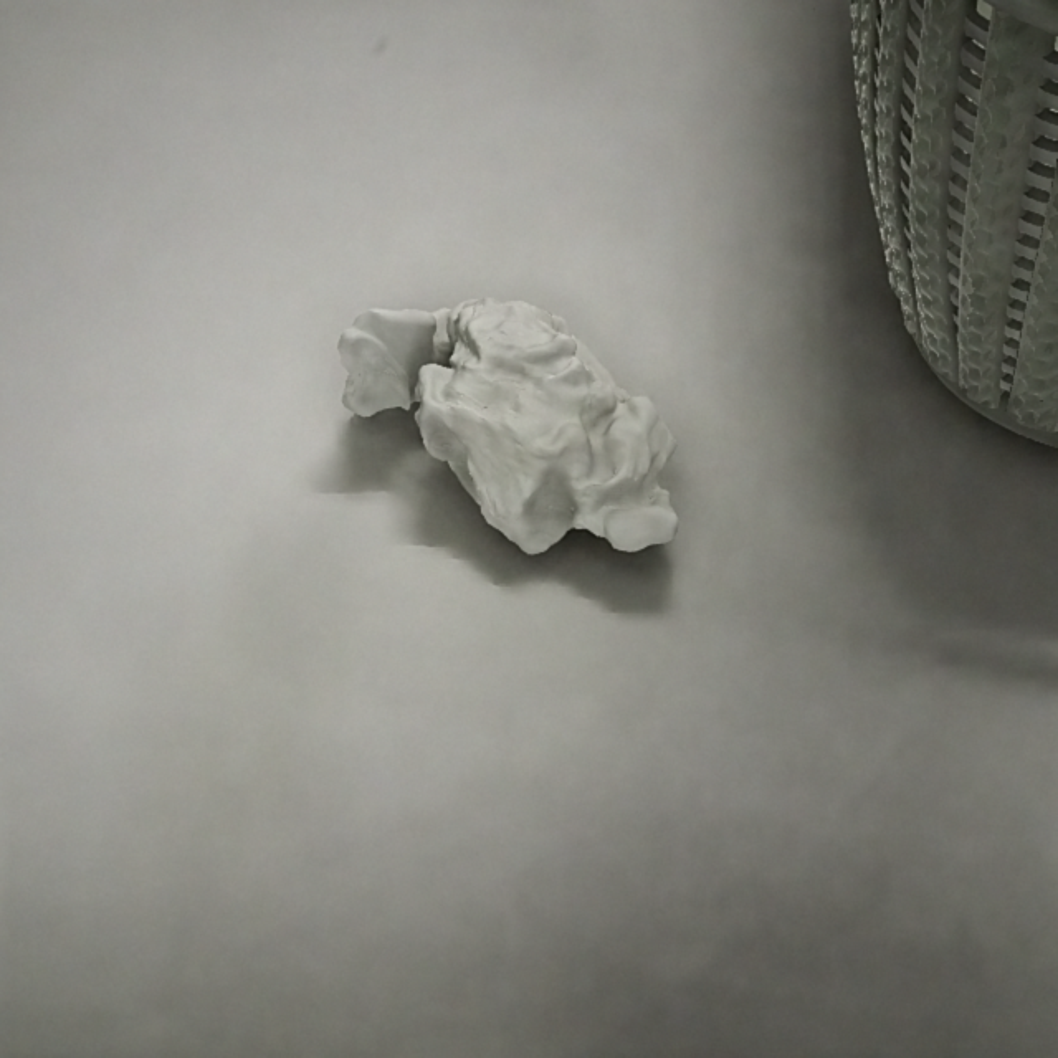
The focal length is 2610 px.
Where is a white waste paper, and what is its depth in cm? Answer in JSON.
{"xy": [600, 473], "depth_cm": 36.8}
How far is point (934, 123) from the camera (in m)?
0.339
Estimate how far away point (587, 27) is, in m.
0.450
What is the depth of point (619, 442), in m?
0.368
